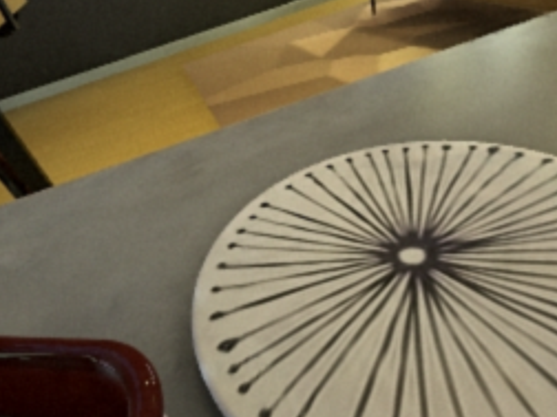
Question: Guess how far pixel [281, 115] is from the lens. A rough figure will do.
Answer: Along the camera's viewing axis, pixel [281, 115] is 18 cm out.

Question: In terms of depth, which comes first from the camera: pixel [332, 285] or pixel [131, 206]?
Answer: Of pixel [131, 206] and pixel [332, 285], the one nearer the lens is pixel [332, 285].

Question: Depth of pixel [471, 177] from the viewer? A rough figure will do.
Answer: The z-distance from the camera to pixel [471, 177] is 10 cm.

